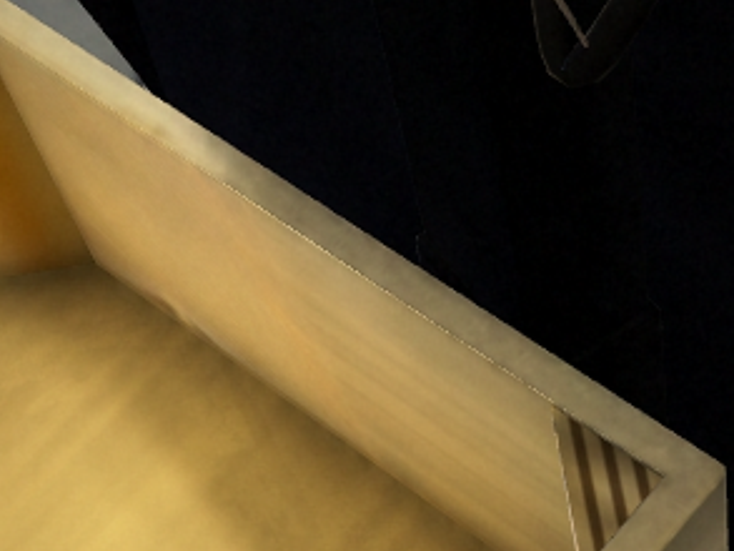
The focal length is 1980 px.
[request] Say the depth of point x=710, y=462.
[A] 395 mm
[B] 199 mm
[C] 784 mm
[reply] [B]
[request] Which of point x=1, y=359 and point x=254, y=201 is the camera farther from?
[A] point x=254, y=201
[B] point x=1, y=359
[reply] [B]
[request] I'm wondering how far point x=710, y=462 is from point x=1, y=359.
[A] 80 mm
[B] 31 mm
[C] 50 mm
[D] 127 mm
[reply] [D]
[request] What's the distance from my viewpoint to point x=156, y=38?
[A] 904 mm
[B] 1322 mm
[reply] [B]
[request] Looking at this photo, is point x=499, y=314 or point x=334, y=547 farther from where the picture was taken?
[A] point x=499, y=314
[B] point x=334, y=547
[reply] [A]
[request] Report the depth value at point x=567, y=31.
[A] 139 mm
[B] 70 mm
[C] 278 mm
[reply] [C]
